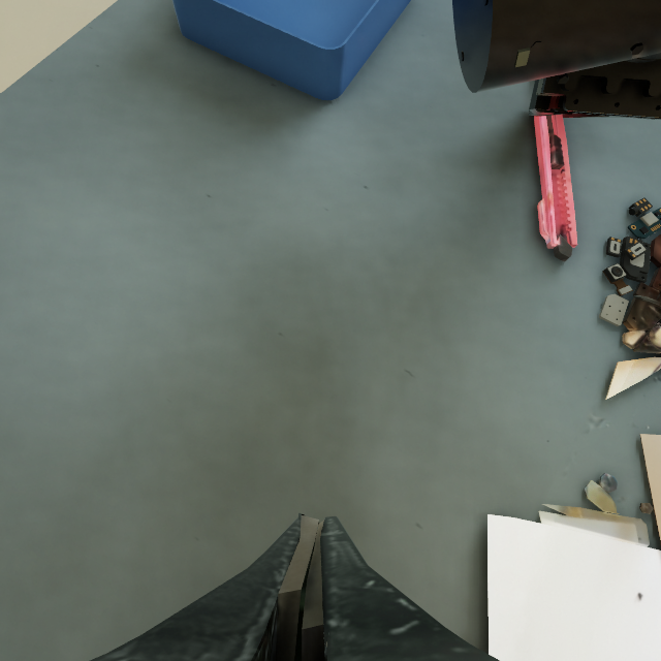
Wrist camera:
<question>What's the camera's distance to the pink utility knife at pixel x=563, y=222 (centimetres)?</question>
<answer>~28.5 cm.</answer>
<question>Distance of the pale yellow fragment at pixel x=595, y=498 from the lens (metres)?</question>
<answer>~0.231 m.</answer>
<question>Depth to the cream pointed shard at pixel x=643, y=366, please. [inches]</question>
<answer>~10.0 in.</answer>
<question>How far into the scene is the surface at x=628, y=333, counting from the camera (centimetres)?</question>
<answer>~26.2 cm.</answer>
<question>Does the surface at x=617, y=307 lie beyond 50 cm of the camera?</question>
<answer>No.</answer>
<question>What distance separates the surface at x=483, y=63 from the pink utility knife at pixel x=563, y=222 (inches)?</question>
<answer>~6.8 in.</answer>
